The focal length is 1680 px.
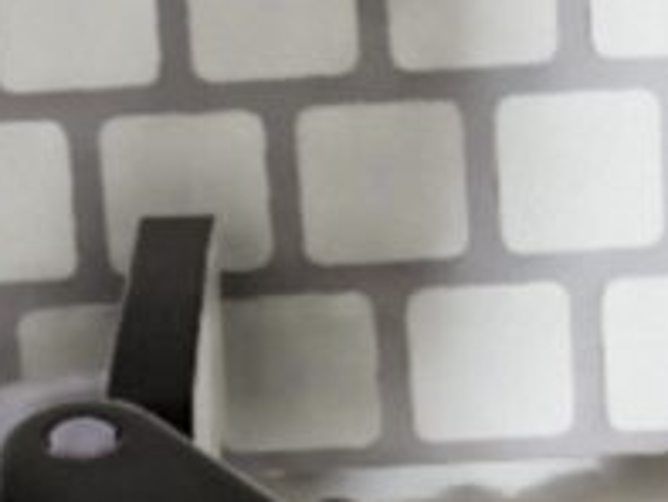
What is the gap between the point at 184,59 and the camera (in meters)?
0.161

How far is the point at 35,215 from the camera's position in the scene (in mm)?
163

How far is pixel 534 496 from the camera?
18.1 centimetres

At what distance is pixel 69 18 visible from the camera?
0.159 meters

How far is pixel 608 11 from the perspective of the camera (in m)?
0.159

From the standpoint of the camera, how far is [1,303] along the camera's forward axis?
166mm

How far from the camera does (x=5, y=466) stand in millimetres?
115
